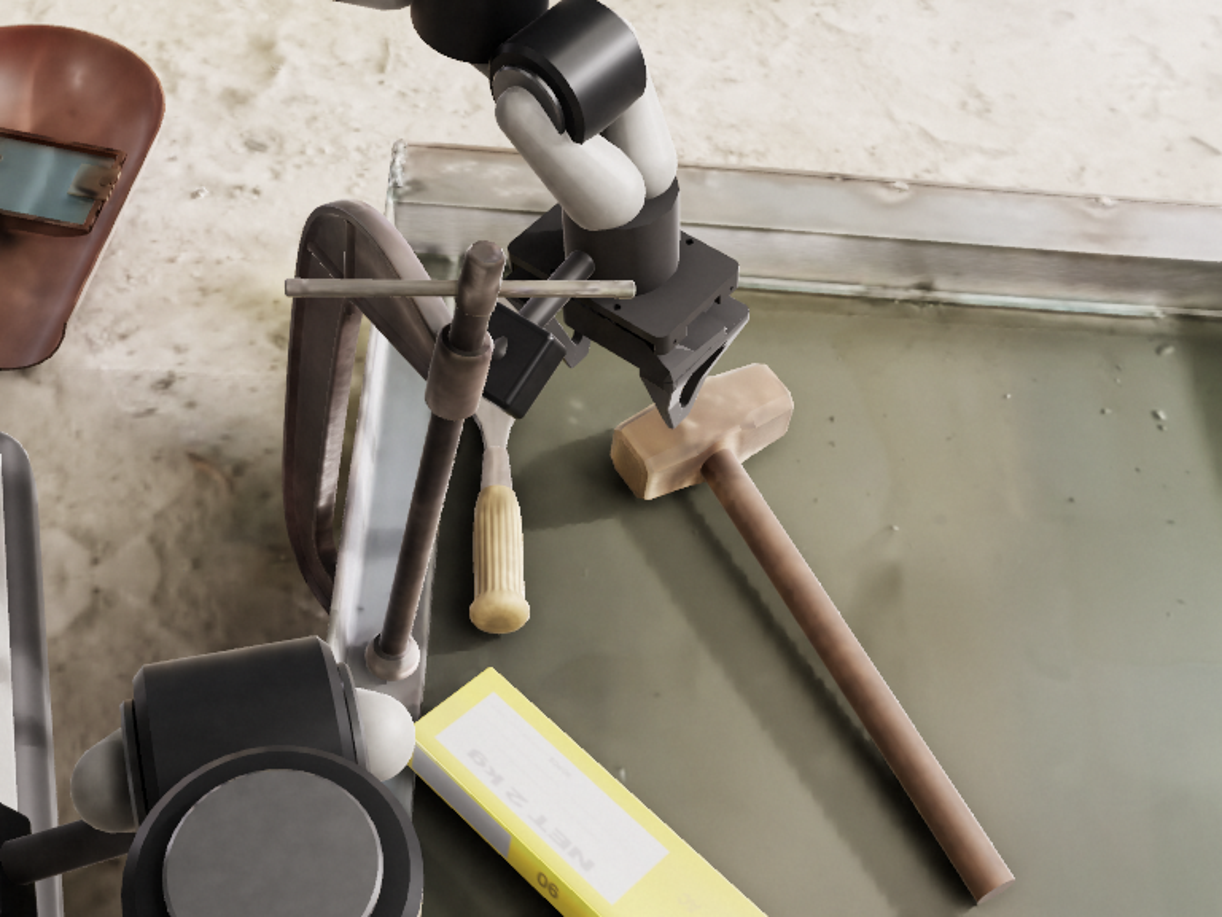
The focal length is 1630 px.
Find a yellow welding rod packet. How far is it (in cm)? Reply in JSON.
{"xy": [540, 780], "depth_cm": 78.8}
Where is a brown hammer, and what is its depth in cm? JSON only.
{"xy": [734, 405], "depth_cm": 92.3}
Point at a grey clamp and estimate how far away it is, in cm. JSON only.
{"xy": [309, 470], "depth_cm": 86.5}
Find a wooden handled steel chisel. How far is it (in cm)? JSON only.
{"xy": [497, 586], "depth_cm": 85.5}
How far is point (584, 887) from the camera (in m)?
0.754
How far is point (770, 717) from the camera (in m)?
0.860
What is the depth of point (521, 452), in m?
0.946
